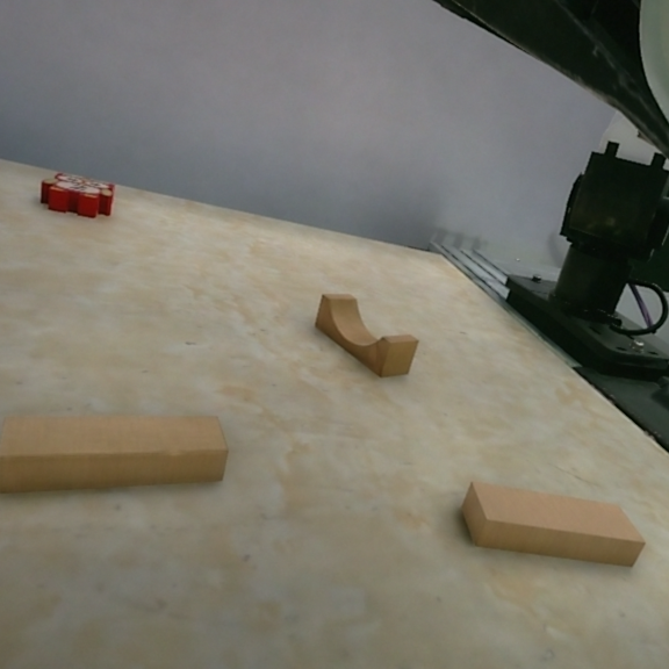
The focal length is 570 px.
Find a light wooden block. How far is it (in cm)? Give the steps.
Position in the image: (126, 461)
Edges: (111, 415), (111, 487)
Size in the image = 487 - 415 = 72 px
True size ≈ 2.9 cm
Distance from the camera = focal length × true size / size in the image = 570 × 2.9 / 72 = 23.0 cm
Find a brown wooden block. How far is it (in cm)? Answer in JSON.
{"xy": [379, 355], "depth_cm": 36.2}
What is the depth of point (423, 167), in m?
0.781
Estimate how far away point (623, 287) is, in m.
0.532
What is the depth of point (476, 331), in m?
0.507
